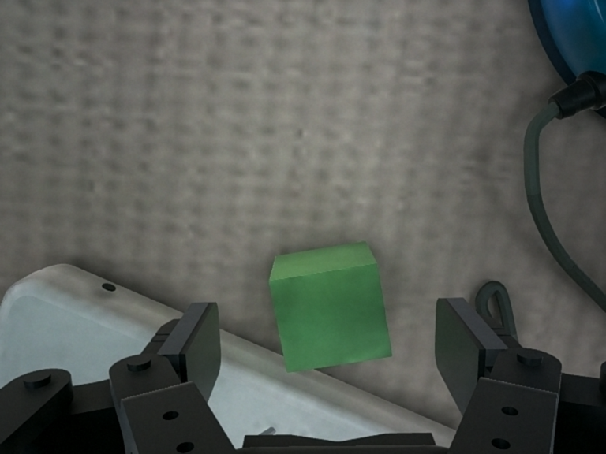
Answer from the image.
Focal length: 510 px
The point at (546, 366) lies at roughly 0.10 meters from the camera.
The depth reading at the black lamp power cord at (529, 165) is 0.17 meters.
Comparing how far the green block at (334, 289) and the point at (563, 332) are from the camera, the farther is the point at (563, 332).
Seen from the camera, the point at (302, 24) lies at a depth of 0.18 meters.
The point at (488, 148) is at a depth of 0.19 meters.
